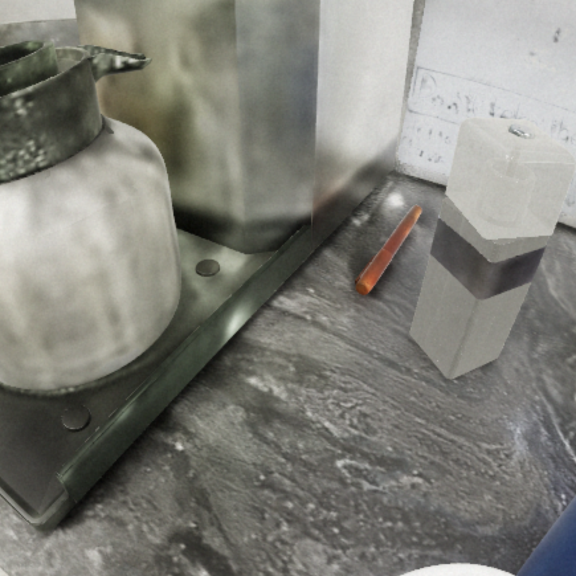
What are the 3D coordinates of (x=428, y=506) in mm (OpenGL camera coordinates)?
(74, -112, -239)

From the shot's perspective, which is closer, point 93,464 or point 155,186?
point 93,464

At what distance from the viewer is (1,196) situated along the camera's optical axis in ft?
0.699

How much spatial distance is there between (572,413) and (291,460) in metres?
0.185

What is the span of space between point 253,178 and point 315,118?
0.057 metres

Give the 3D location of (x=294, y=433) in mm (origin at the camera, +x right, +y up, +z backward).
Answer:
(4, -81, -273)

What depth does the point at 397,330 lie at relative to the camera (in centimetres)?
33.8

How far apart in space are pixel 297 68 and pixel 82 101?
12.8 centimetres

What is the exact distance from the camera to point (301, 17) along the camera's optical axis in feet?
0.872

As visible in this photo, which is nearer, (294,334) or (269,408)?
(269,408)

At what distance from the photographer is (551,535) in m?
0.152

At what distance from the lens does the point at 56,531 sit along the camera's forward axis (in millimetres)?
219

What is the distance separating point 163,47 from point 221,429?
0.240m

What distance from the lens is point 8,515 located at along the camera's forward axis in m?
0.222

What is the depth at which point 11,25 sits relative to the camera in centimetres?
84.4

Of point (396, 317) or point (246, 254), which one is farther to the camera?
point (246, 254)

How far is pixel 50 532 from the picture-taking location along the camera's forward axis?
0.218 m
